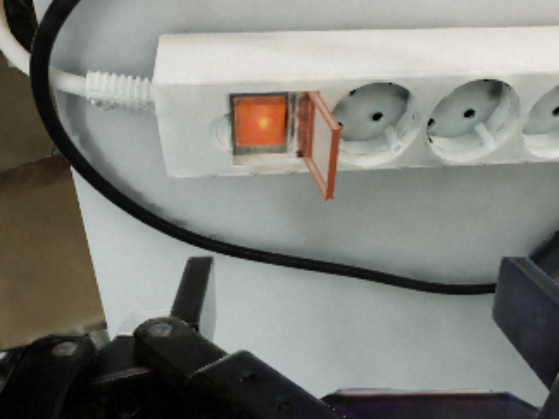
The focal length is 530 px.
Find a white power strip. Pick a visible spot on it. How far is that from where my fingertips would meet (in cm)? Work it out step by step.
Where the fingertips would meet: at (350, 267), depth: about 17.2 cm
White power strip: at (223, 81), depth: about 19.3 cm
Ahead = object depth - fingertip depth = 19.3 - 17.2 = 2.1 cm
Right of the fingertips: about -4.4 cm
Down from the fingertips: about -6.6 cm
Distance = sqrt(ahead^2 + right^2 + down^2) = sqrt(2.1^2 + (-4.4)^2 + (-6.6)^2) = 8.2 cm
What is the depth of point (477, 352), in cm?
42.3
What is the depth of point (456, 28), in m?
0.23
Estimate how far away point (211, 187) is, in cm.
27.9
